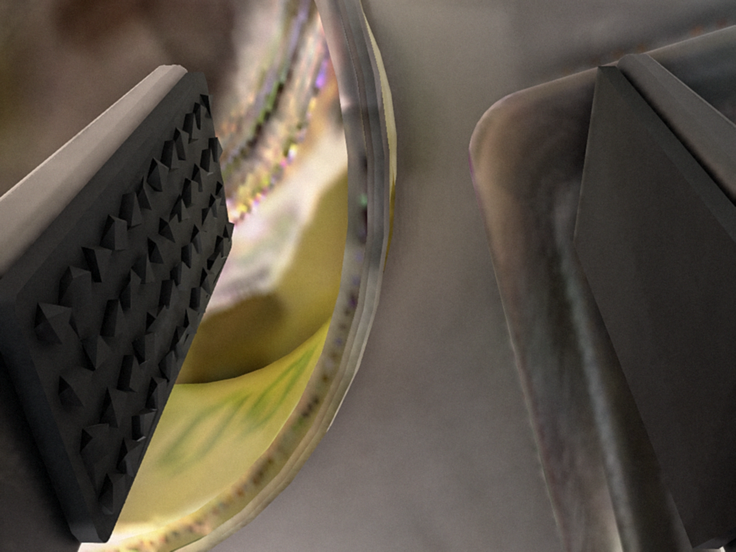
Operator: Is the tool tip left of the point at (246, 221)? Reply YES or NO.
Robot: NO
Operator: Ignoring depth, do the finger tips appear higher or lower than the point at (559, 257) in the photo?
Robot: higher
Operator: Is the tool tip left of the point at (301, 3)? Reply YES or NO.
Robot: NO
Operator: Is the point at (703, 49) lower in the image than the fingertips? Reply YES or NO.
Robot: NO
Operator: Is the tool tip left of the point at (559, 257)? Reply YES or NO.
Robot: YES
